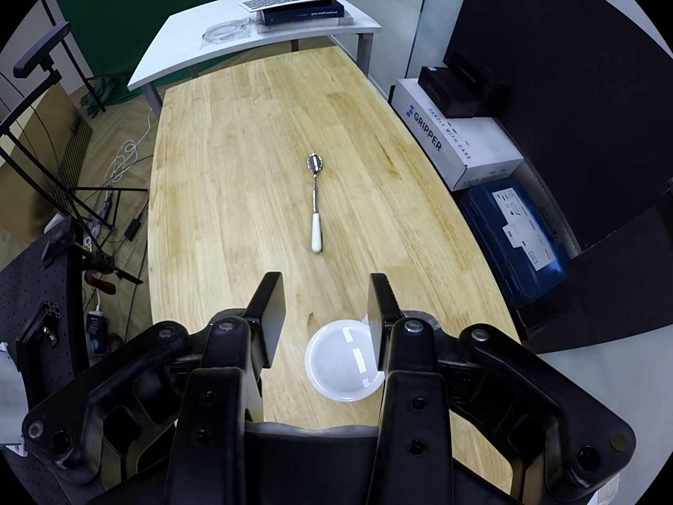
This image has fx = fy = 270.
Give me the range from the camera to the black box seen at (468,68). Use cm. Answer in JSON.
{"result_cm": 64.1}
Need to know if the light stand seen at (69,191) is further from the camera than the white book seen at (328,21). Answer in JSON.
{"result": true}
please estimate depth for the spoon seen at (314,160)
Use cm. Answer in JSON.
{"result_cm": 43.3}
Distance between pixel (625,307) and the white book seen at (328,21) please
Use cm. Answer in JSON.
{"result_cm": 122.3}
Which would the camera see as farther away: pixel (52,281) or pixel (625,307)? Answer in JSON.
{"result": "pixel (625,307)"}
